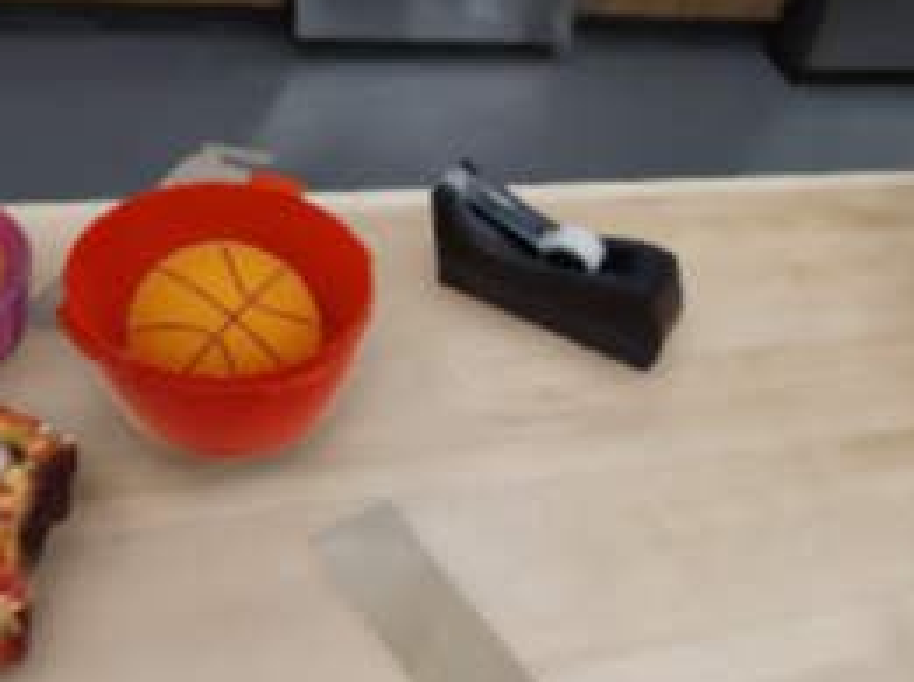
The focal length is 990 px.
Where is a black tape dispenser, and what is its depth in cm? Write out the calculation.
Position in the image: (632, 313)
Edges: (431, 211), (678, 324)
Size in pixels = √((678 − 431)² + (324 − 211)²) = 272 px
True size ≈ 15.7 cm
Distance = focal length × true size / size in pixels = 990 × 15.7 / 272 = 57.1 cm
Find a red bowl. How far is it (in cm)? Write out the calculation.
Position in the image: (211, 417)
Edges: (119, 203), (329, 412)
Size in pixels = √((329 − 119)² + (412 − 203)²) = 296 px
True size ≈ 14.4 cm
Distance = focal length × true size / size in pixels = 990 × 14.4 / 296 = 48.2 cm
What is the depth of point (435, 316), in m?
0.587
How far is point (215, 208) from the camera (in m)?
0.511
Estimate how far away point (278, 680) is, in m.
0.423
